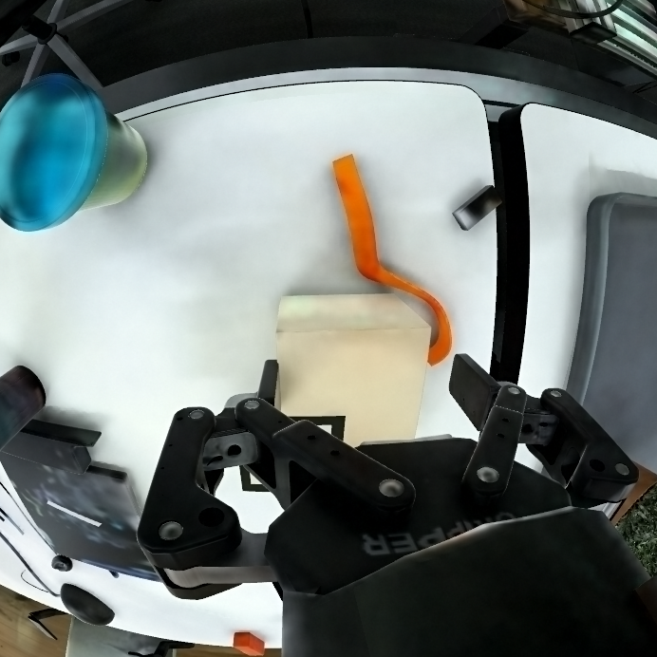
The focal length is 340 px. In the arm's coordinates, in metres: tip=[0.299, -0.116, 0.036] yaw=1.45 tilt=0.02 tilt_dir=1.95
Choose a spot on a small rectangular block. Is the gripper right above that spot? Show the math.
Small rectangular block: at (487, 197)
Going straight down, the gripper lands at: (352, 333)
Offset right in the picture ≈ 0.082 m
Offset up in the picture ≈ 0.090 m
Picture right, in the arm's axes = (cos(yaw), sin(yaw)) = (cos(1.45), sin(1.45)) = (0.121, 0.993)
Picture up, in the arm's axes = (-sin(yaw), cos(yaw)) = (-0.993, 0.121)
Move = offset right · picture right + offset up · picture up = 0.082 · (0.121, 0.993) + 0.090 · (-0.993, 0.121) = (-0.079, 0.092) m
Target = tip + move = (0.299, -0.116) + (-0.079, 0.092) = (0.220, -0.024) m
Length of the move = √((-0.079)² + 0.092²) = 0.121 m
Lined up (within 0.02 m)? 0.121 ≥ 0.02, so no
